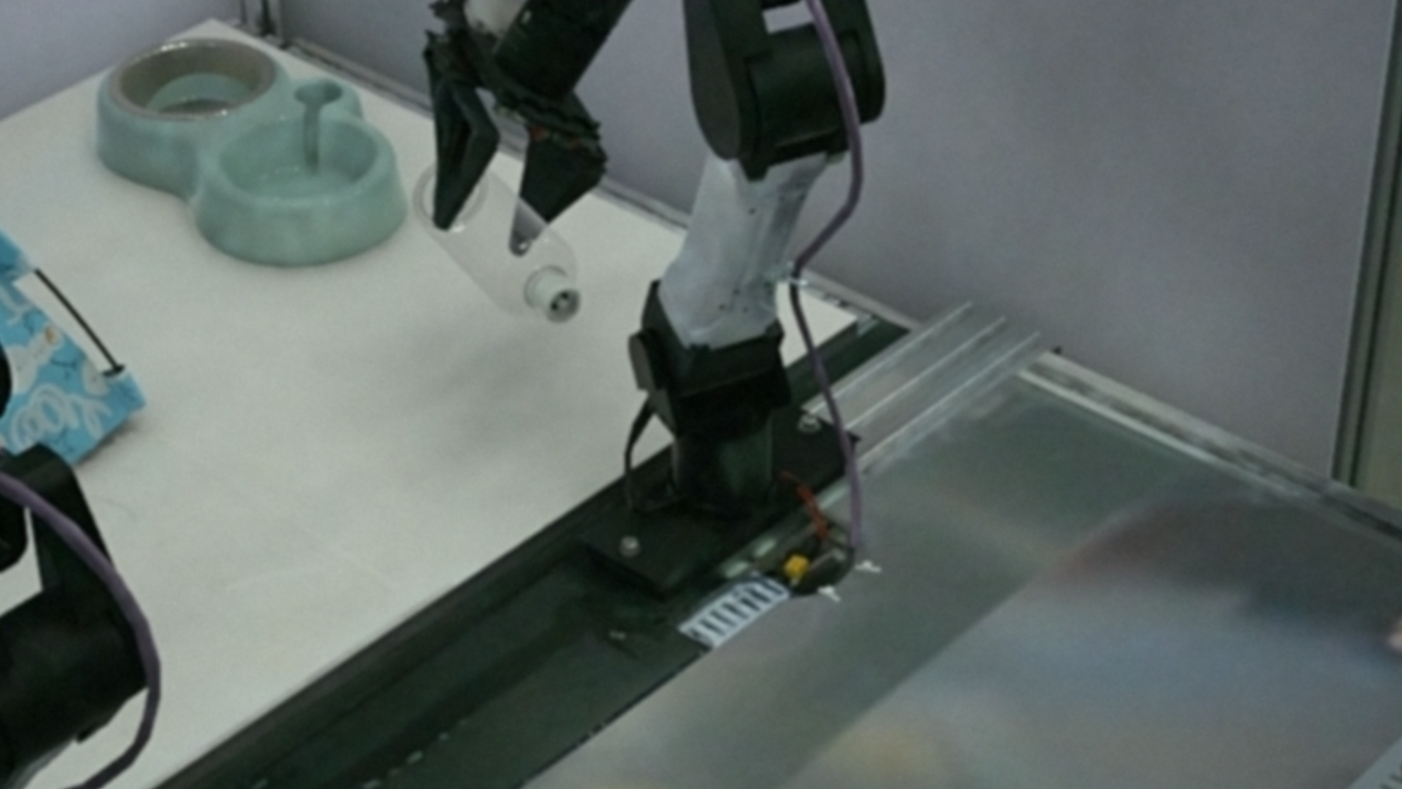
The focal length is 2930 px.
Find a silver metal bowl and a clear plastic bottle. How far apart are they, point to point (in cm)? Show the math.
Silver metal bowl: at (138, 79), depth ≈ 234.4 cm
Clear plastic bottle: at (504, 240), depth ≈ 182.8 cm
Gap in the image plane ≈ 34.9 cm
Depth gap = 234.4 - 182.8 = 51.6 cm
Straight-line distance = sqrt(gap in the image plane^2 + depth gap^2) = sqrt(34.9^2 + 51.6^2) = 62.3 cm
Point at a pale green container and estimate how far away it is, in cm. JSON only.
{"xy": [280, 204], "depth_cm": 215.9}
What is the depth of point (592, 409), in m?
2.02
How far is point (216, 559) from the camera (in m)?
1.90
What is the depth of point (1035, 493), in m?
1.92
